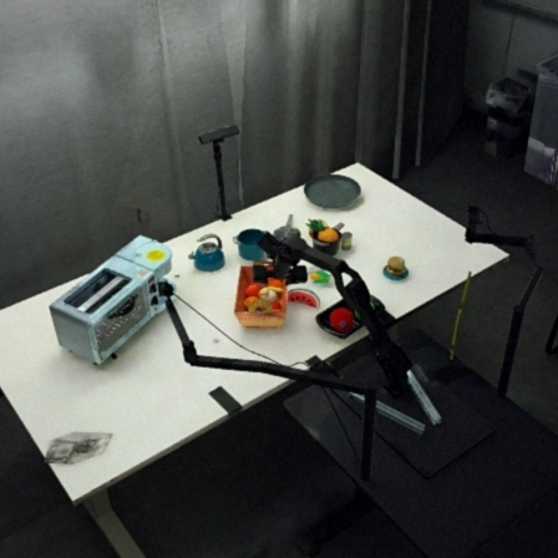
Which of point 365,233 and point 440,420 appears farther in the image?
point 365,233

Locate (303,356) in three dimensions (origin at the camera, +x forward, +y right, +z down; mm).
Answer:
(2620, 83, 262)

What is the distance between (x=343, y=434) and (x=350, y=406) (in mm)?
106

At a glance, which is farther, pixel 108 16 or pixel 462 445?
pixel 108 16

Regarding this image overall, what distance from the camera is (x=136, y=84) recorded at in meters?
3.231

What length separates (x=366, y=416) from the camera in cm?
210.4

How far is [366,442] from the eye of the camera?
85.42 inches

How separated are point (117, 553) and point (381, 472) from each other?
1.106 metres

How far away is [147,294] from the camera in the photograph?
8.797 feet

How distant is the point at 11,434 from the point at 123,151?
4.268 ft

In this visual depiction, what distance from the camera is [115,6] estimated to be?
2.996 metres

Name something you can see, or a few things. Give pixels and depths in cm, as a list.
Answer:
- dark grey oval dish (349,191): 340.4 cm
- teal kettle (216,264): 297.4 cm
- light blue toaster oven (96,313): 251.2 cm
- clear plastic packet (69,445): 235.1 cm

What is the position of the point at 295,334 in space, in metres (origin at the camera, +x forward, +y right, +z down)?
(2.706, 0.059, 0.192)

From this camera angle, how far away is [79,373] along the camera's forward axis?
8.504 ft

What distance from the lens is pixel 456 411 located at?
8.045 ft

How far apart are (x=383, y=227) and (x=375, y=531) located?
1194mm

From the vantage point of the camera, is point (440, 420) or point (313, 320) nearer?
point (440, 420)

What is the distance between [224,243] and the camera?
3133 millimetres
